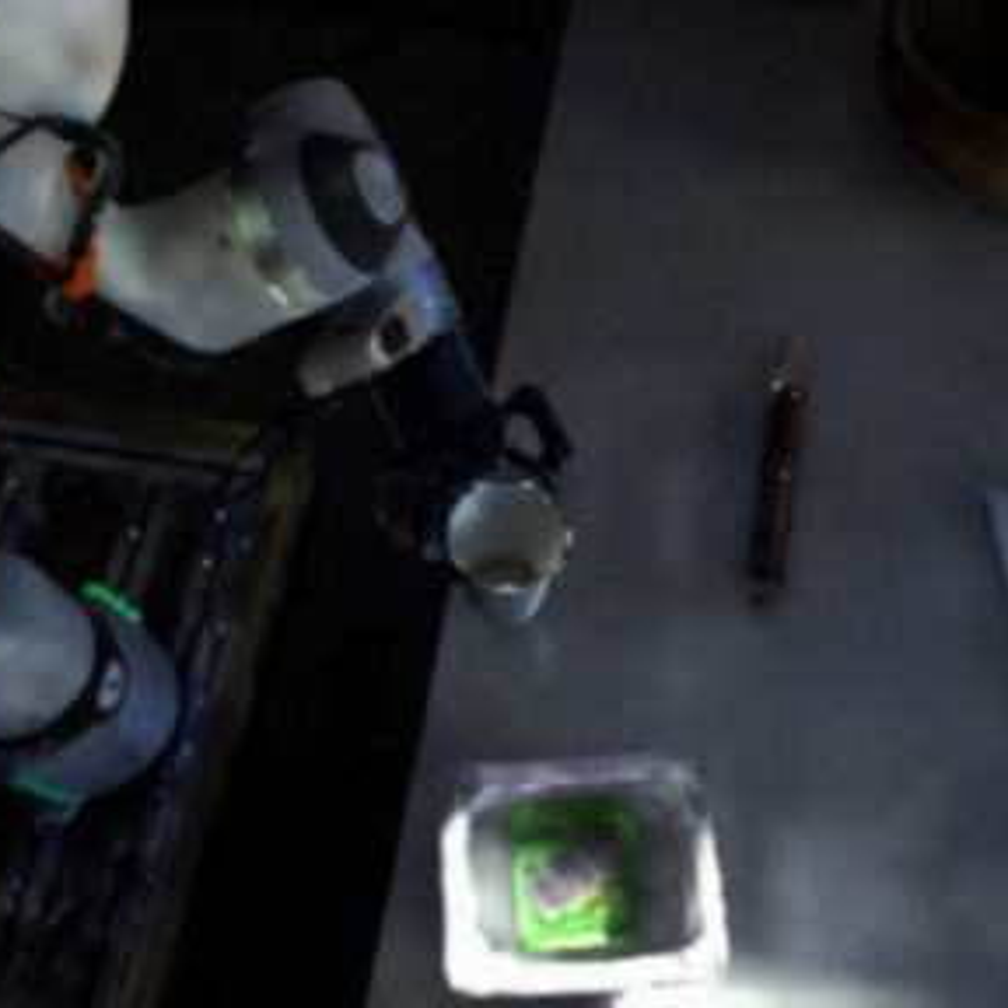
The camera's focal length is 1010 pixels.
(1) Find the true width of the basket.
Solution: 0.184 m.
